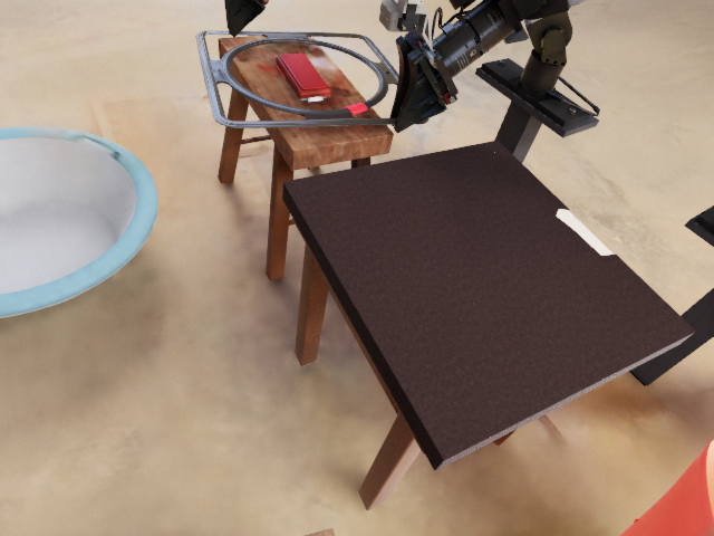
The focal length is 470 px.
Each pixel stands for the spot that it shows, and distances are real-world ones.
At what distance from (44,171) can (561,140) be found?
132.0cm

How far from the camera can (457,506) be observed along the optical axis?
684 mm

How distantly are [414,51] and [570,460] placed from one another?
0.664m

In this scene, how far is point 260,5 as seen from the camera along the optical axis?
0.788 meters

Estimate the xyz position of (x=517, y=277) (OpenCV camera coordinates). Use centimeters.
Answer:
(17.4, 1.0, 51.5)

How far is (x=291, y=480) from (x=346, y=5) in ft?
5.645

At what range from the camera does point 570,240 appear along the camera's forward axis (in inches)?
22.40

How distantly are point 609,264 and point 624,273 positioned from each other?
18 mm

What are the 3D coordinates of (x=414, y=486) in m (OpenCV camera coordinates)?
(0.084, 0.319, 0.692)

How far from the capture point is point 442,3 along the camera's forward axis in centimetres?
196.2

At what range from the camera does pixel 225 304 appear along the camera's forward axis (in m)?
0.841

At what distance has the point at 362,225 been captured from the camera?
1.746ft

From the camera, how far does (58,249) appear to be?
0.850 meters

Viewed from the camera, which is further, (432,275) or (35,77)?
(35,77)

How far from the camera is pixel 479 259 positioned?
0.525 m

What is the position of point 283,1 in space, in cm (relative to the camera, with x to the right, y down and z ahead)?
(-26.6, -97.0, 172.5)

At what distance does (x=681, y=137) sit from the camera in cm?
153.9

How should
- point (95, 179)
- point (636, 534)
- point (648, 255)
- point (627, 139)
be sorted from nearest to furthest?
point (636, 534), point (95, 179), point (648, 255), point (627, 139)

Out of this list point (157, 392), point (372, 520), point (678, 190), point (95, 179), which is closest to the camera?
point (372, 520)

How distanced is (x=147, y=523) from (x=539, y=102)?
88.6cm

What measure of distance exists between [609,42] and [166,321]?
2080 mm

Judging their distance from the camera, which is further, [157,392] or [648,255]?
[648,255]
